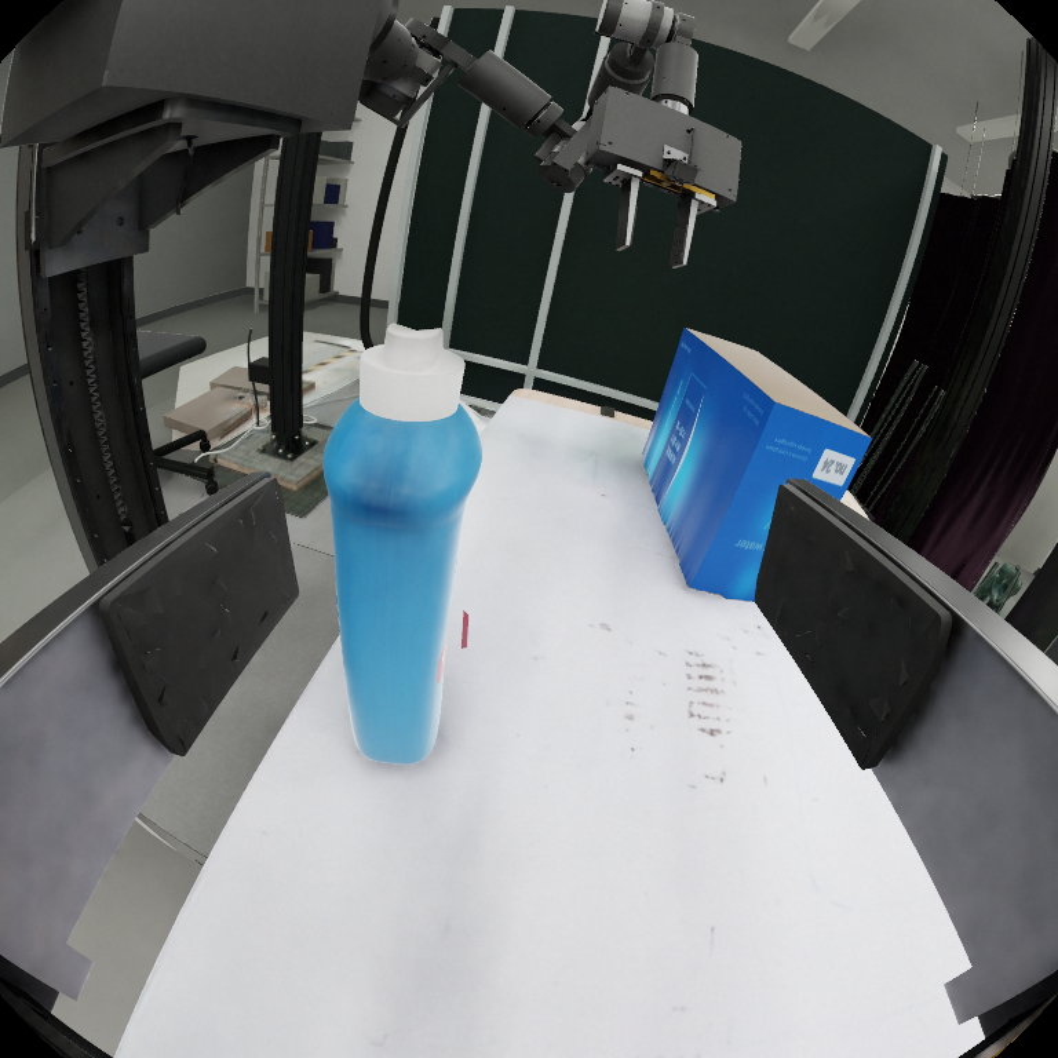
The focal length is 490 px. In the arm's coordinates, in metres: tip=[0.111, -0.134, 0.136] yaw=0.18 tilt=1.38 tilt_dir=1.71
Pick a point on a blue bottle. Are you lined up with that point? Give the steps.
Blue bottle: at (407, 544)
Where the gripper would land if lowered vertically: (451, 855)
Error right in the picture: about -0.028 m
Error up in the picture: about 0.046 m
Picture right, in the arm's axes = (cos(yaw), sin(yaw)) = (cos(0.18), sin(0.18)) = (0.984, 0.179)
Picture up, in the arm's axes = (-sin(yaw), cos(yaw)) = (-0.179, 0.984)
Move = error right * picture right + error up * picture up = -0.028 * (0.984, 0.179) + 0.046 * (-0.179, 0.984) = (-0.036, 0.040) m
Target = tip + move = (0.111, -0.134) + (-0.036, 0.040) = (0.075, -0.094) m
Length of the move = sqrt((-0.036)^2 + 0.040^2) = 0.054 m
Lined up (within 0.02 m)? 0.054 >= 0.02, so no
